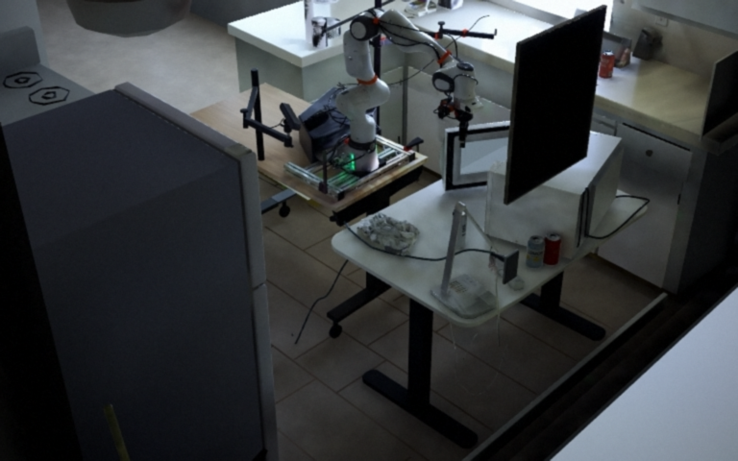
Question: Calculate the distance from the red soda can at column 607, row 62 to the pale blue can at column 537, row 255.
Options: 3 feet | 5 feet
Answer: 5 feet

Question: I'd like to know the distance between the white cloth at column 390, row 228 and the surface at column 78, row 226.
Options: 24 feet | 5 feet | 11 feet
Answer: 5 feet

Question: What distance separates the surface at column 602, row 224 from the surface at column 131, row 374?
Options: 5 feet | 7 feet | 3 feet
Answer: 7 feet

